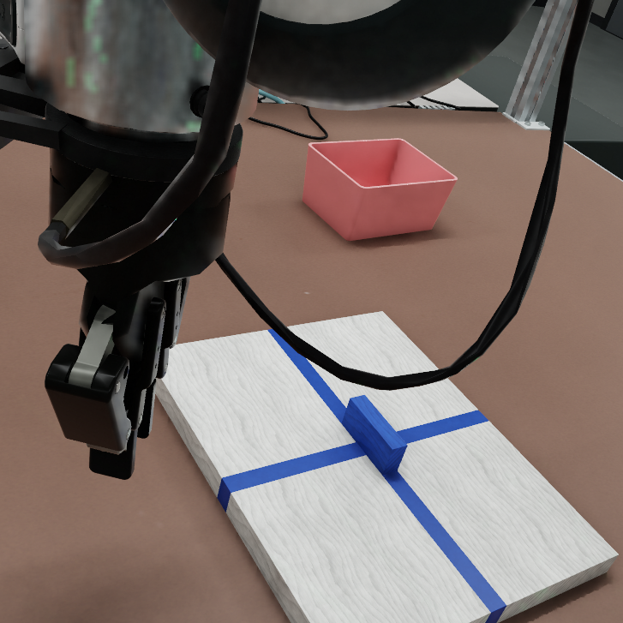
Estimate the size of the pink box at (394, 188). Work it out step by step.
Actual span ~ 17.4 cm
Endpoints: (302, 193), (454, 185)
Apparent span = sqrt((454 - 302)**2 + (193 - 185)**2) = 152 px
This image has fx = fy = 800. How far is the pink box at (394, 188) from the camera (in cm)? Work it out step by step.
Distance = focal length * actual span / apparent span = 800 * 17.4 / 152 = 91.6 cm
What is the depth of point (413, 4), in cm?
15.2
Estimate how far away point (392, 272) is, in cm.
85.9
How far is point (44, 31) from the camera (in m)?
0.270
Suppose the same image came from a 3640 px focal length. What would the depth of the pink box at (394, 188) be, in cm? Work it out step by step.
Distance = focal length * actual span / apparent span = 3640 * 17.4 / 152 = 416.7 cm
